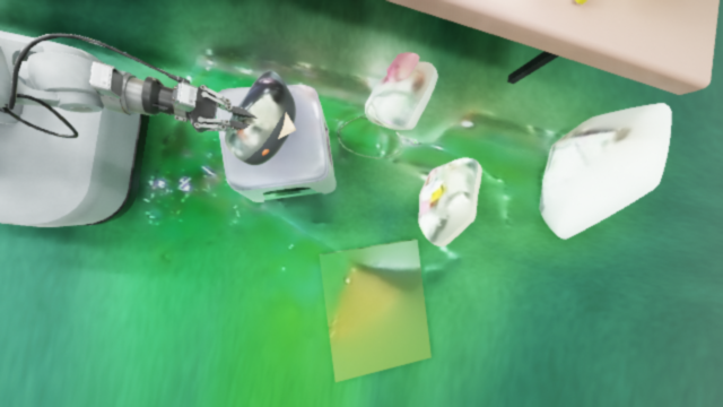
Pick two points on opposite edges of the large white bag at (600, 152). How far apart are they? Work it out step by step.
Real span ~ 45.5 cm
Edges: (583, 122), (630, 204)
Span in pixels = sqrt((630 - 583)**2 + (204 - 122)**2) = 95 px
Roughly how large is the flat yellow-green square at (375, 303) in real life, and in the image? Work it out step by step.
Real span ~ 60.6 cm
Edges: (368, 246), (383, 369)
Span in pixels = sqrt((383 - 368)**2 + (369 - 246)**2) = 124 px
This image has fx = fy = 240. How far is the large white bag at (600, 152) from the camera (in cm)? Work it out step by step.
Distance from the camera = focal length * real span / span in pixels = 240 * 45.5 / 95 = 114.9 cm
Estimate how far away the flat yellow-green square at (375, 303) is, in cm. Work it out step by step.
Distance from the camera = focal length * real span / span in pixels = 240 * 60.6 / 124 = 117.3 cm
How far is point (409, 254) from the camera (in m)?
1.20
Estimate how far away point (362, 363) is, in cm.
115.0
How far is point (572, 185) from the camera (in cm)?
120.5
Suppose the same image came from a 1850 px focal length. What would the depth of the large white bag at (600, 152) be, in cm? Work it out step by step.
Distance from the camera = focal length * real span / span in pixels = 1850 * 45.5 / 95 = 886.1 cm
